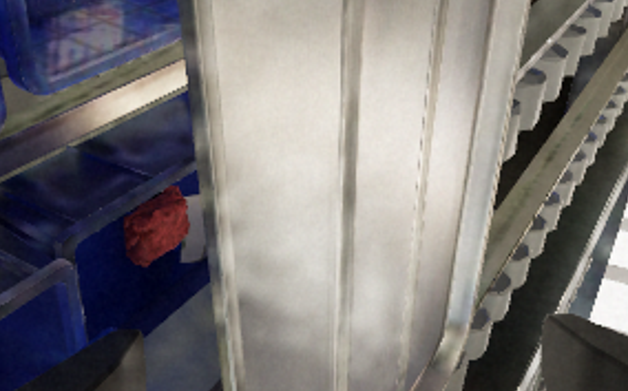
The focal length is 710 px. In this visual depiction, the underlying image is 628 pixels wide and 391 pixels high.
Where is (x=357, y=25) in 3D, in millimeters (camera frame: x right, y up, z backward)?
(9, 34, -140)

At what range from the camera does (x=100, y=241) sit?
0.93 m

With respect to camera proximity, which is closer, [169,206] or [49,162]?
[49,162]

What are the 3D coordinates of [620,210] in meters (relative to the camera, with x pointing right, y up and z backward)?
(0.419, -0.021, -0.975)

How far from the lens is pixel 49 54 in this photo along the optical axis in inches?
26.36

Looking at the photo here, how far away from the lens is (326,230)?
6.29 inches

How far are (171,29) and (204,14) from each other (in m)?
0.70

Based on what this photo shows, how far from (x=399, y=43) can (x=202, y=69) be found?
8.3cm

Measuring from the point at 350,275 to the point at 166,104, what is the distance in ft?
2.63

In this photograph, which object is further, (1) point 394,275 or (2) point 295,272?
(1) point 394,275

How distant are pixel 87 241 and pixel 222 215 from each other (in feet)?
2.82

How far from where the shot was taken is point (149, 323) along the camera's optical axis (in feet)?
3.42

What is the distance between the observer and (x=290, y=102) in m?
0.13

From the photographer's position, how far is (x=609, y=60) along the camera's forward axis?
737 millimetres

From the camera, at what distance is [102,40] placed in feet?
2.31

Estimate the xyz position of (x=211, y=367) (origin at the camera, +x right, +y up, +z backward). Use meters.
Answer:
(-0.025, -0.041, -0.171)

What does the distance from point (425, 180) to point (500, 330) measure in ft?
1.17

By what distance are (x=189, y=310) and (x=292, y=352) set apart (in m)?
0.04

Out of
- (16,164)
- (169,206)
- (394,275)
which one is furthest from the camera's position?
(169,206)

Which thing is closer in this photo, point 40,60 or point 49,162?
point 40,60

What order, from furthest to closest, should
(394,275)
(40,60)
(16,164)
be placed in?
(16,164), (40,60), (394,275)

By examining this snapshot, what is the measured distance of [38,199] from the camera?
739mm

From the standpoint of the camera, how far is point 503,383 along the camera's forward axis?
0.49m
